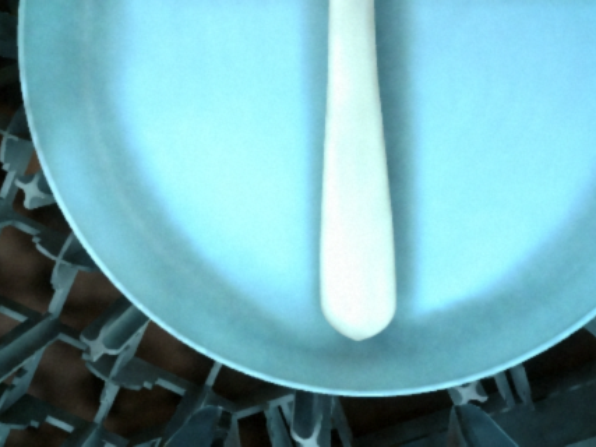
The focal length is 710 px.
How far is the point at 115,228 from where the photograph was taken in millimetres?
206

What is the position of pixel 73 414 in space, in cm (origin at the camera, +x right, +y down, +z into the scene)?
(-10.4, 8.8, 33.0)

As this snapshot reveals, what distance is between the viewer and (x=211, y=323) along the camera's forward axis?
0.207 m

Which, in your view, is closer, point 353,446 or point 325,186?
point 325,186

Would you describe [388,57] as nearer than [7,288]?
Yes

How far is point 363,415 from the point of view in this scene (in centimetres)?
32.4

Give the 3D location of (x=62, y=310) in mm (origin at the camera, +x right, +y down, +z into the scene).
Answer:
(-107, 40, 323)

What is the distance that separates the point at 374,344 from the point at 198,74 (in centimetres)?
9.5

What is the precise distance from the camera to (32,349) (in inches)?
11.04

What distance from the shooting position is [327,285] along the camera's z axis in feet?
0.684

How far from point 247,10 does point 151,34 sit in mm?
29

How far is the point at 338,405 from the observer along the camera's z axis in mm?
312

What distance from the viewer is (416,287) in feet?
0.699

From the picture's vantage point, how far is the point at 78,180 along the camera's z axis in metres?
0.202

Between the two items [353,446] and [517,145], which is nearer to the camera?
[517,145]

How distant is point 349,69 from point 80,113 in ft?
0.260

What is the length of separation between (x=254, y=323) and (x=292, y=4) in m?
0.094

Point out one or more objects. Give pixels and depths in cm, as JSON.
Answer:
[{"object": "white spoon", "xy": [356, 125], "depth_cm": 19.5}]
